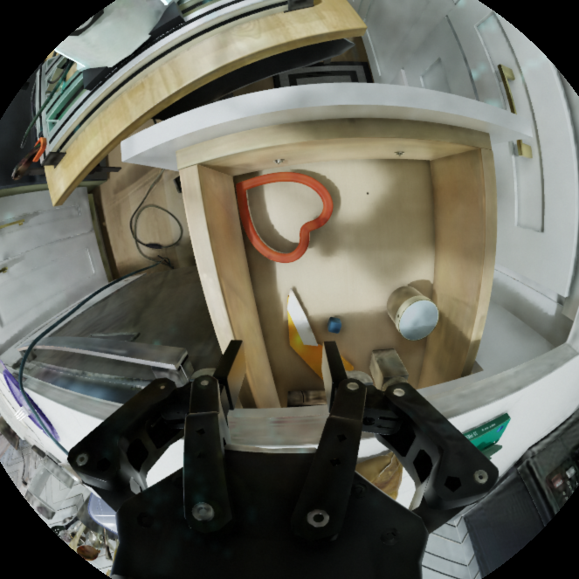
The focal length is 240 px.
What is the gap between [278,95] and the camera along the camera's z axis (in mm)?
120

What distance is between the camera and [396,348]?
33.4cm

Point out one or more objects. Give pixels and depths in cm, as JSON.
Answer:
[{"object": "round jar", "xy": [412, 320], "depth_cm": 25.3}, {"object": "heart shaped biscuit cutter", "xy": [286, 258], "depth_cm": 25.2}]

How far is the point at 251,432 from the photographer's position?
16.2 cm

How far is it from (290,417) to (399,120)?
10.17 inches

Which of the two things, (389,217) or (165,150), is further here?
(389,217)

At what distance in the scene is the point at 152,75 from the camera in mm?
200

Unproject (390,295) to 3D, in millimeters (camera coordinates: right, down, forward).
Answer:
(136, 8, 297)

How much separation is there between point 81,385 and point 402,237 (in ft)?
1.706

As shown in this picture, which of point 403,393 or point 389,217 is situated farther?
point 389,217

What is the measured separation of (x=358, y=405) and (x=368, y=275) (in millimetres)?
242

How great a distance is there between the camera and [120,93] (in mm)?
202

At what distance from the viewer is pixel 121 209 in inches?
38.21

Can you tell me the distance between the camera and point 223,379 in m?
0.097

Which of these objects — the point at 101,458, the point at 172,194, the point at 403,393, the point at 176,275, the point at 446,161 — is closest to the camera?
the point at 101,458

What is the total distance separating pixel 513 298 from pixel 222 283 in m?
0.459

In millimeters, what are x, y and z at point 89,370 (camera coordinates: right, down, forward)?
(-345, 138, 286)

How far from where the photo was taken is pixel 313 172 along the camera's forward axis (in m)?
0.255
